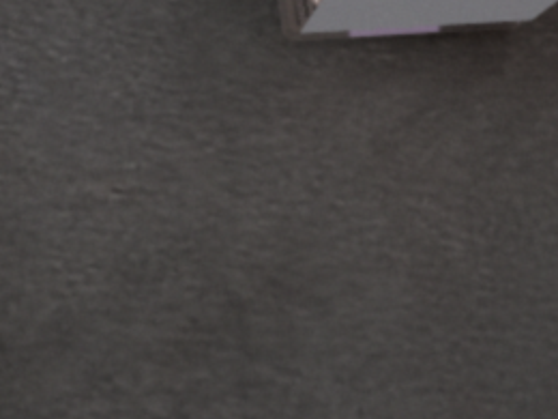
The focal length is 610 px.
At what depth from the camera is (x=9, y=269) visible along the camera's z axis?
0.164 metres

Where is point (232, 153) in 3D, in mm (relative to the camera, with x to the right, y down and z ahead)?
(-16, -17, 196)

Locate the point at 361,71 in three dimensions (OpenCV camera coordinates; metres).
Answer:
(0.023, -0.043, 0.218)

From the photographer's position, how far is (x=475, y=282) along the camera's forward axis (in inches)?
8.01

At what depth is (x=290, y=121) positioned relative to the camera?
204 millimetres

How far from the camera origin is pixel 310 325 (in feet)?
0.603

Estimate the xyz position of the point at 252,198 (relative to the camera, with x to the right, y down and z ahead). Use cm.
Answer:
(-1.0, -0.3, 19.3)

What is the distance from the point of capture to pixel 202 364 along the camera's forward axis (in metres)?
0.171

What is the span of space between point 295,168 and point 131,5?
0.075 metres

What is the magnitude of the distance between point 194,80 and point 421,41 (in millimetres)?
78

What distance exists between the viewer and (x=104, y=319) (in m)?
0.167

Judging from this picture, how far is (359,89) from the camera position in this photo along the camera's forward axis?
0.709 ft

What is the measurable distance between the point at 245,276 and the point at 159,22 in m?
0.088

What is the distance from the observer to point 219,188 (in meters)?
0.191

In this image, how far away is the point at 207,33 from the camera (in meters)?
0.207

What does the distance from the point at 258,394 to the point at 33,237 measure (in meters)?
0.080
